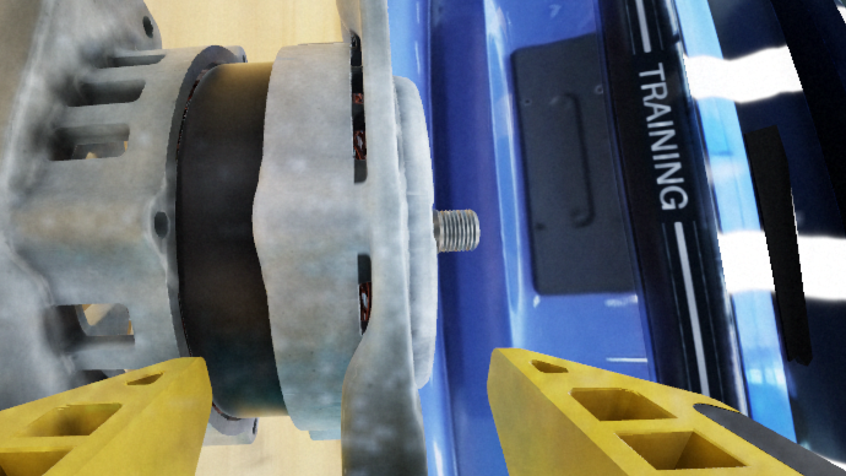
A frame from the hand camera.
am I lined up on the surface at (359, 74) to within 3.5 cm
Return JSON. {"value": false}
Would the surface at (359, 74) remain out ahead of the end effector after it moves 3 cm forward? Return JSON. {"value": true}
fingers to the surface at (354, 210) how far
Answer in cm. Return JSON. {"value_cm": 3.6}
